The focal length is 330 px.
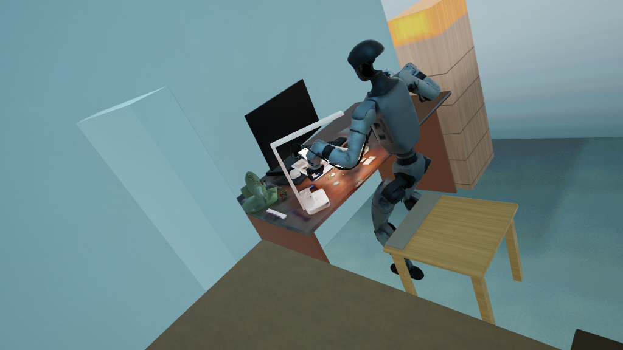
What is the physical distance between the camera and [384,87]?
4.241 feet

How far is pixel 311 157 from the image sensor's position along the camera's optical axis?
138.4cm

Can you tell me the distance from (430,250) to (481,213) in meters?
0.288

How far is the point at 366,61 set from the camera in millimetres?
1244

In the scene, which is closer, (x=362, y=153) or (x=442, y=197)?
(x=362, y=153)

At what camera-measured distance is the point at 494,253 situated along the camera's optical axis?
125.0 centimetres

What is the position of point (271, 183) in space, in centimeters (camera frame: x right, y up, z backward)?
(-22.0, -4.8, -180.8)

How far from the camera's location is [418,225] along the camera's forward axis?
1513mm

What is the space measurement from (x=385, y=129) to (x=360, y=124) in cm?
14.1

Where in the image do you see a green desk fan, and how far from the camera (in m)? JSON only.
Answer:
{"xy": [254, 200], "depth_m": 1.712}

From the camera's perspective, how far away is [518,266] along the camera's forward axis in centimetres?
153.0

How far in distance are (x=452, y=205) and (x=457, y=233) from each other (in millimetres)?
193

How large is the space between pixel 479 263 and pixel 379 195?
49.1 centimetres

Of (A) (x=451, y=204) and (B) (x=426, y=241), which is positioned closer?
(B) (x=426, y=241)

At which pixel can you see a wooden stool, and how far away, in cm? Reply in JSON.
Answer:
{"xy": [456, 241], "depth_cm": 135.9}

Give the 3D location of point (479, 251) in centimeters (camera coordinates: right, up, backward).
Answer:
(64.3, -29.3, -127.4)

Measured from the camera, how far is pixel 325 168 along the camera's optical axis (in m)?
1.693

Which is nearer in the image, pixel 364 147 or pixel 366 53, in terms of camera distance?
pixel 366 53

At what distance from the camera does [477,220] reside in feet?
4.633
